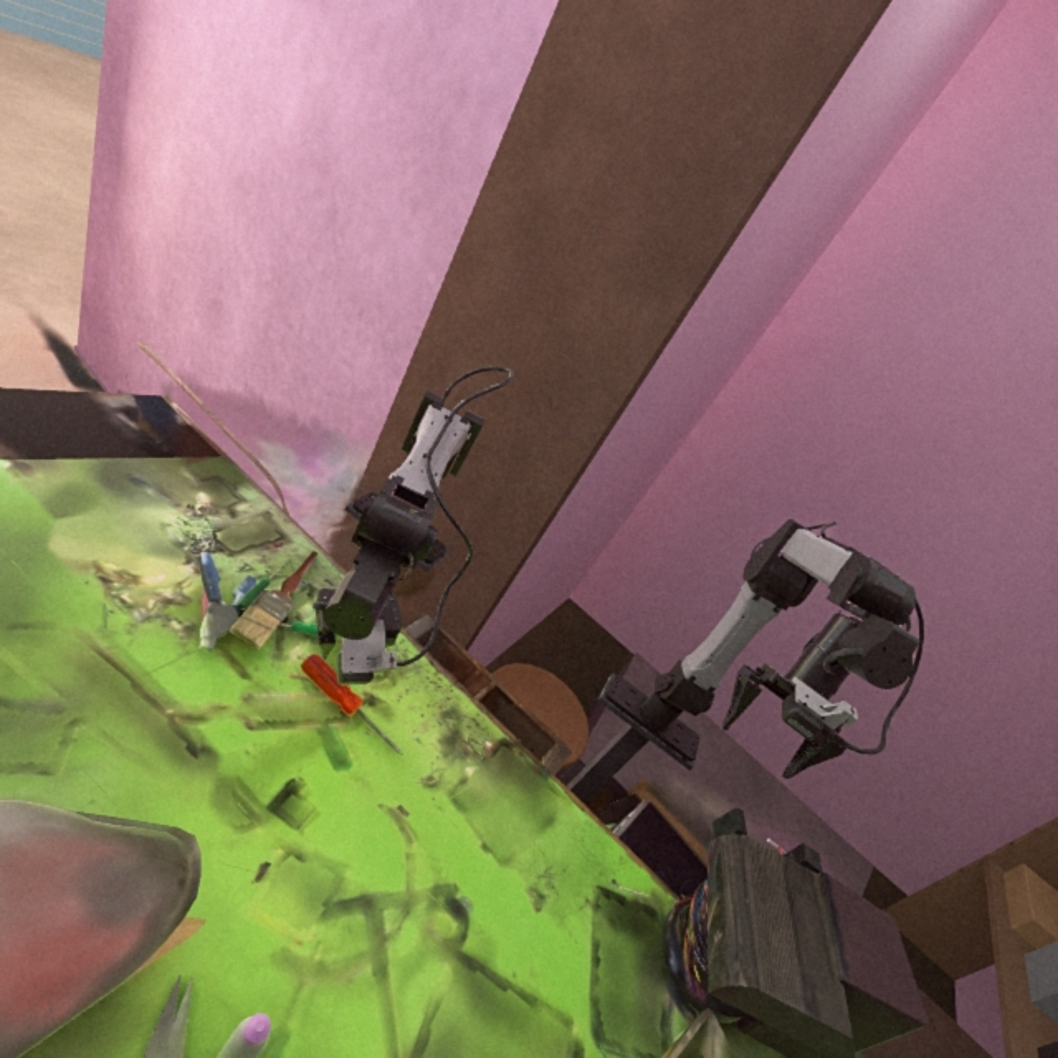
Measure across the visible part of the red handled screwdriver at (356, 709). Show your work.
Real size ≈ 19.8 cm
Endpoints: (305, 658), (402, 755)
Size in the image = √((402 - 305)² + (755 - 658)²) = 137 px
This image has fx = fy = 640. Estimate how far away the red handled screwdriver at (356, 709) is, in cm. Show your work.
Depth = focal length · real size / size in the image = 640 · 19.8 / 137 = 92.5 cm
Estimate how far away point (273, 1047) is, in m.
0.622
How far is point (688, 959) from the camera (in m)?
0.852
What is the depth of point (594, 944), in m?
0.847
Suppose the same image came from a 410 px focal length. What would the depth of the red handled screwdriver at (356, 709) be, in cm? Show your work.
Depth = focal length · real size / size in the image = 410 · 19.8 / 137 = 59.3 cm
